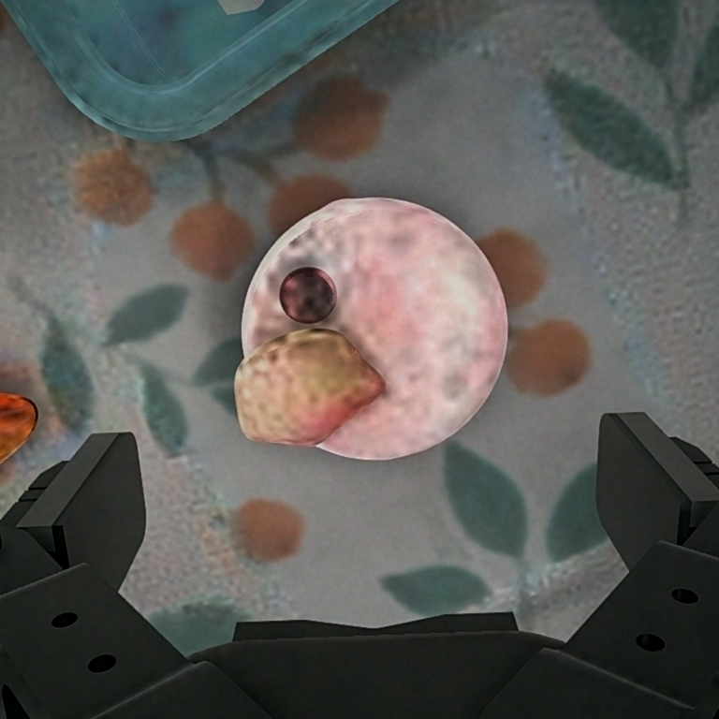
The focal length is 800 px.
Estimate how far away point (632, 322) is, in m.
0.224
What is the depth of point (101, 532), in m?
0.126
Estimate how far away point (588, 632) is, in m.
0.074
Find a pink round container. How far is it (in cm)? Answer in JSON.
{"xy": [355, 277], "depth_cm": 18.8}
